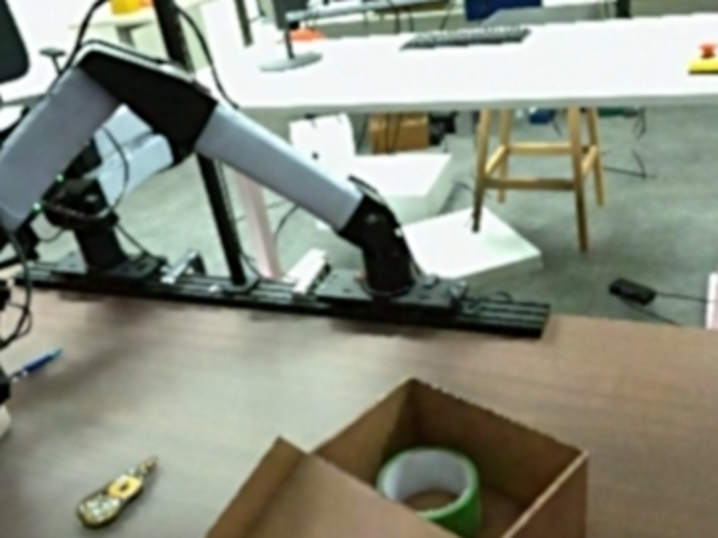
<question>Between pixel (149, 323) and pixel (271, 99), which is nearer the lens?</question>
<answer>pixel (149, 323)</answer>
<question>Between pixel (236, 82) and pixel (711, 331), which is nearer the lens?</question>
<answer>pixel (711, 331)</answer>
<question>Between pixel (713, 509) and pixel (546, 289), which is nearer the lens?</question>
<answer>pixel (713, 509)</answer>
<question>What's the distance to pixel (258, 299) from the camera position? Don't use digits.</question>
<answer>one hundred three centimetres</answer>
